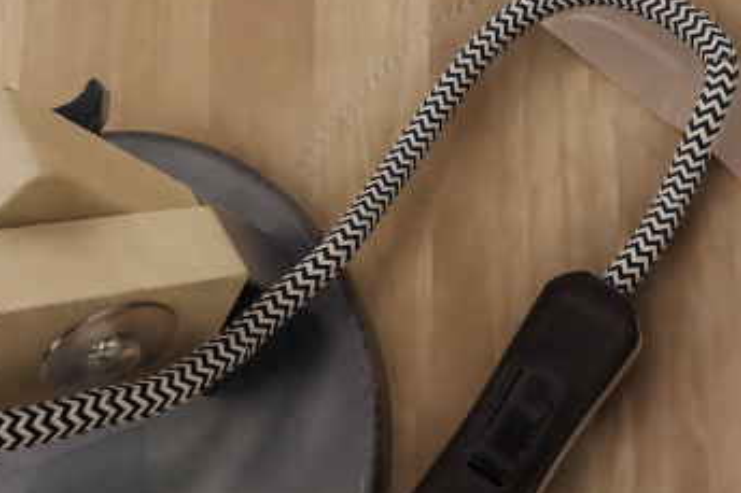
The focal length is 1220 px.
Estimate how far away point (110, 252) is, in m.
0.183
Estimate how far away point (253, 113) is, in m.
0.270
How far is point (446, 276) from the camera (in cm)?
24.4
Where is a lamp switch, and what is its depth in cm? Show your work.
Location: (462, 491)
Endpoints: (472, 404), (562, 462)
Size in pixels = √((562 - 472)² + (462 - 404)²) = 107 px
Real size ≈ 1.9 cm
Depth = focal length × real size / size in pixels = 1220 × 1.9 / 107 = 21.7 cm
